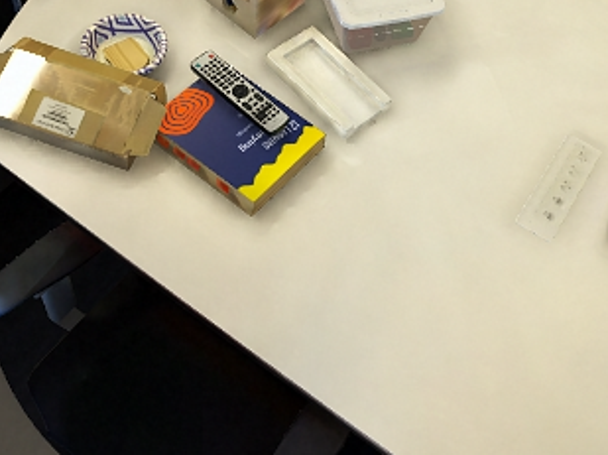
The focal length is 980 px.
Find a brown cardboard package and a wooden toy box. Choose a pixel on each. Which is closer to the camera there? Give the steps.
Brown cardboard package: pixel (24, 97), depth ≈ 162.7 cm
Wooden toy box: pixel (264, 6), depth ≈ 180.0 cm
Comparison: 162.7 < 180.0
Answer: brown cardboard package
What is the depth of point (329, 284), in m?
1.571
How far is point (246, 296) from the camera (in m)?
1.536
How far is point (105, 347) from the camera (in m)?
1.721
